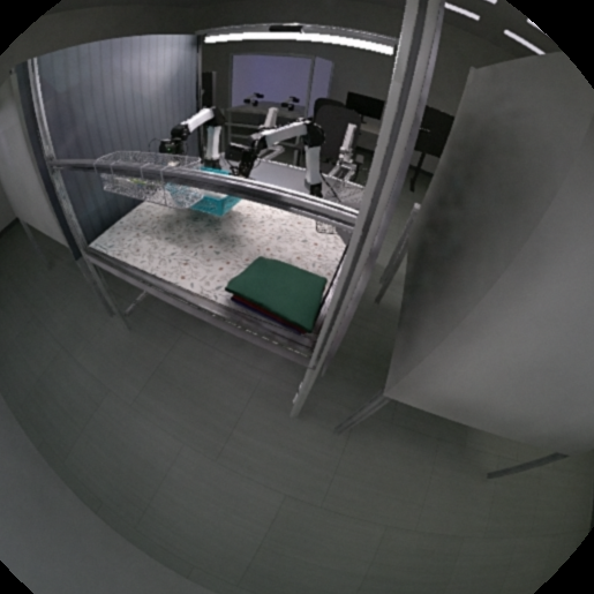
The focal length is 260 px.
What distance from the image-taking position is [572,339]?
338 millimetres

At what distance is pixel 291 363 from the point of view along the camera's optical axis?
1.56 metres

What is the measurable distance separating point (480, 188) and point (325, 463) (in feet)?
4.52

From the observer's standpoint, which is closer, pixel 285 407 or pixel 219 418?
pixel 219 418

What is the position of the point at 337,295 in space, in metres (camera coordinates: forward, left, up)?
(0.550, -0.086, 0.003)

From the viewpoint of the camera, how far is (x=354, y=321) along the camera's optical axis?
6.012ft

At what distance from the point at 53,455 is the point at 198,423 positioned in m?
1.03

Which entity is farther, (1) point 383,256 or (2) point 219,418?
(1) point 383,256

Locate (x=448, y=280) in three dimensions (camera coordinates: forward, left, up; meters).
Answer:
(0.611, -0.398, 0.046)

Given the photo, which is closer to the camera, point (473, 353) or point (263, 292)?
point (473, 353)

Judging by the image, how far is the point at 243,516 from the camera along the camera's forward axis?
95.2 centimetres

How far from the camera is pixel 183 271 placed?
0.92 metres

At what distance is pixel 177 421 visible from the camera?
121.9 centimetres

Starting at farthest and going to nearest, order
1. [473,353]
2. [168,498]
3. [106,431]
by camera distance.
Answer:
[106,431] > [168,498] > [473,353]

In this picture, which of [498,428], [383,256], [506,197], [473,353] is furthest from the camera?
[383,256]

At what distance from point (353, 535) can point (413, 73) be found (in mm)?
1671

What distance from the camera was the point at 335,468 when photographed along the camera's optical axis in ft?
3.85

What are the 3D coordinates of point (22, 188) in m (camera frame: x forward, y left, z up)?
(0.832, 1.615, 0.682)

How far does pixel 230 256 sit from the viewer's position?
39.24 inches

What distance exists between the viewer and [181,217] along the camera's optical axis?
3.752 feet

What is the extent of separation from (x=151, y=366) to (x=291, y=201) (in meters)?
1.44

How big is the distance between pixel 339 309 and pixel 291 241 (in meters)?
0.58

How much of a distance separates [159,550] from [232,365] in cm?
119.1
